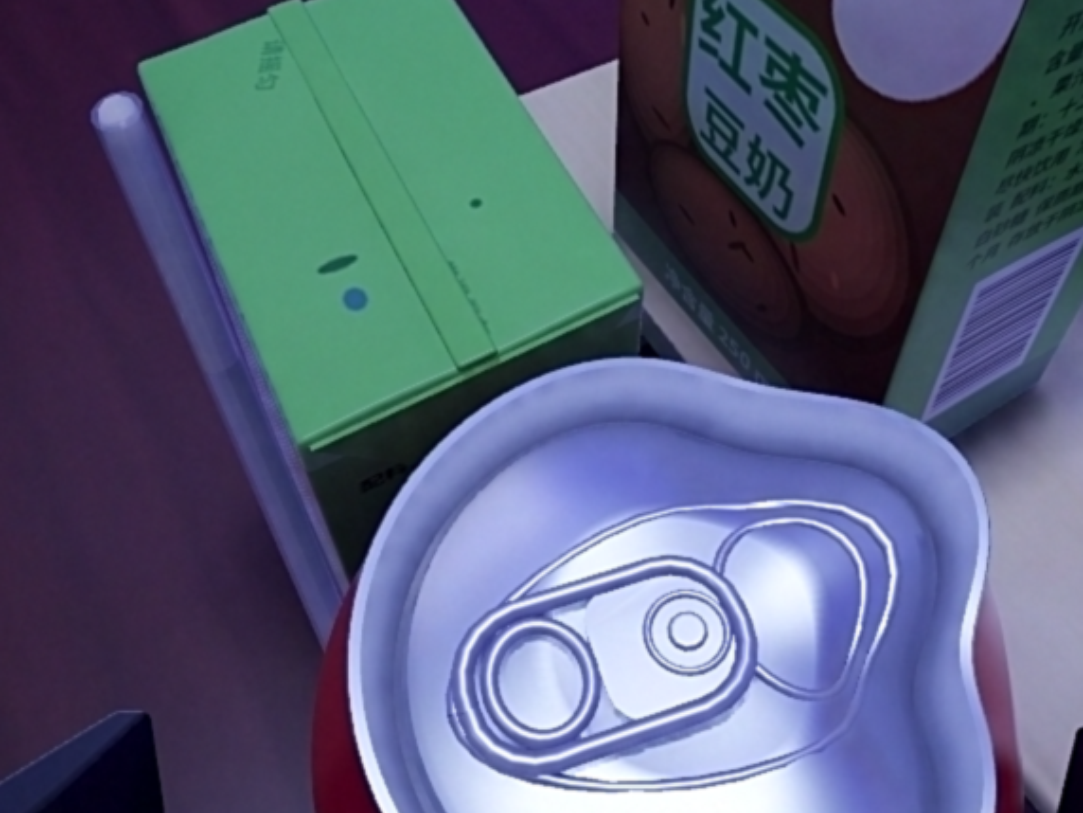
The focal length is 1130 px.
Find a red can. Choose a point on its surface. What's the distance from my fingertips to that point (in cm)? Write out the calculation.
Where the fingertips would meet: pixel (608, 774), depth: about 10.7 cm
Red can: pixel (620, 664), depth: about 9.1 cm
Forward = object depth - fingertip depth = 9.1 - 10.7 = -1.6 cm
Right of the fingertips: about 0.1 cm
Down from the fingertips: about -1.5 cm
Total distance = sqrt(forward^2 + right^2 + down^2) = sqrt((-1.6)^2 + 0.1^2 + (-1.5)^2) = 2.2 cm
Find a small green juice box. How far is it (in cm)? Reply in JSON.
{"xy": [319, 243], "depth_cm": 12.8}
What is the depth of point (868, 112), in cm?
11.9
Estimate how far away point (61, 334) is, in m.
0.248
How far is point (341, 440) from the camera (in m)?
0.114
